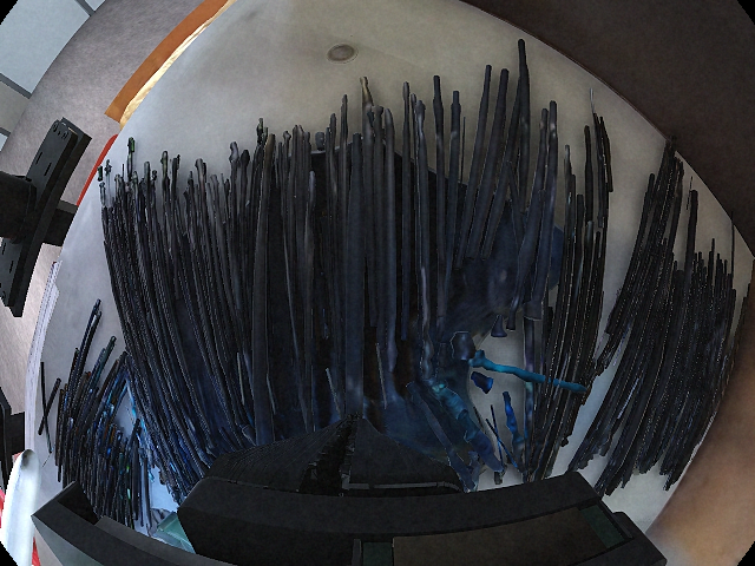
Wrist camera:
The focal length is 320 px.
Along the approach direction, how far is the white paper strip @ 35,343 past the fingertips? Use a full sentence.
Only counting the approach direction, the white paper strip @ 35,343 is forward of the fingertip plane by 4.8 centimetres.
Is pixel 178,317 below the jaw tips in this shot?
No.
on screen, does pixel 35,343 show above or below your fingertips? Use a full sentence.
Pixel 35,343 appears above the fingertips in the frame.
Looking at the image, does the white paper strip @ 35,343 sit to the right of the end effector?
No
